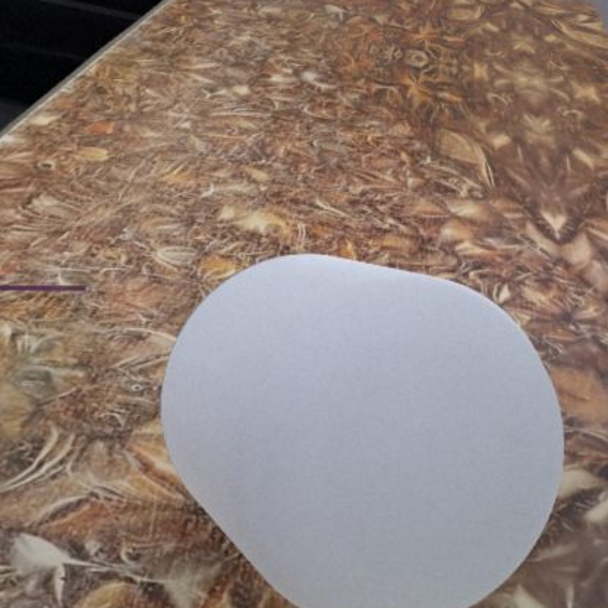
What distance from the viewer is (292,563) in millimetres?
363

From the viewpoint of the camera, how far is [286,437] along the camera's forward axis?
35.5 centimetres

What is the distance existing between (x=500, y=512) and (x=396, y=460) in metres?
0.045

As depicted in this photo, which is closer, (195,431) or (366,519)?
(366,519)

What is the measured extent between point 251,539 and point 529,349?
11.5 cm

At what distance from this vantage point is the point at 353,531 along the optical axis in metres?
0.361

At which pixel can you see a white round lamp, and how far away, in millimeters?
(301, 440), 355 millimeters

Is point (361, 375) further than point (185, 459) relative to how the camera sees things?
No

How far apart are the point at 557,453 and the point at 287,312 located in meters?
0.107

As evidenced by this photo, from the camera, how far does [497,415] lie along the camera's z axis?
374 millimetres

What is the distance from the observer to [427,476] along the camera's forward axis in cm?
36.6

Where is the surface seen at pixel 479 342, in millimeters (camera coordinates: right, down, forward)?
(59, 13, 373)

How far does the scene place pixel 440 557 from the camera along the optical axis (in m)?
0.373

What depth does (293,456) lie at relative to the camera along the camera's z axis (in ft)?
1.165

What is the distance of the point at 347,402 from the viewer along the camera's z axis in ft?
1.168

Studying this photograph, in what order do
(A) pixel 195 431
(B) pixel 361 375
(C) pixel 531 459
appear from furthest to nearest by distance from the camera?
1. (A) pixel 195 431
2. (C) pixel 531 459
3. (B) pixel 361 375

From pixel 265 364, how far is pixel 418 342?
5.0 centimetres

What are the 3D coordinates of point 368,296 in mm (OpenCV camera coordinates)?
(21, -2, 369)
